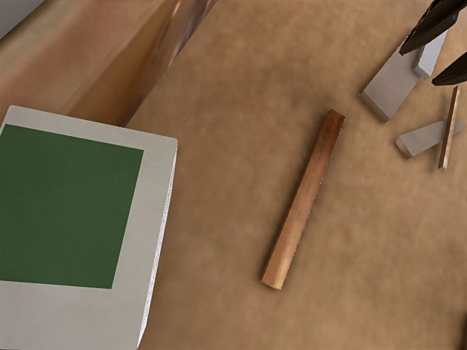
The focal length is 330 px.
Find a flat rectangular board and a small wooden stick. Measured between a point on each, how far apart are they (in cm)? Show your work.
Flat rectangular board: at (381, 94), depth ≈ 32.9 cm
Small wooden stick: at (445, 149), depth ≈ 32.7 cm
Offset in the image plane ≈ 8.4 cm
Depth offset = 32.9 - 32.7 = 0.2 cm
Total distance = sqrt(offset in the image plane^2 + depth offset^2) = sqrt(8.4^2 + 0.2^2) = 8.4 cm
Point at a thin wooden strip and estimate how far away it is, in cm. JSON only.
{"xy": [305, 194], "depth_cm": 26.6}
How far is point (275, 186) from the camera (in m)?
0.270
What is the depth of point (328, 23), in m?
0.352
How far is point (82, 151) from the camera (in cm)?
12.4
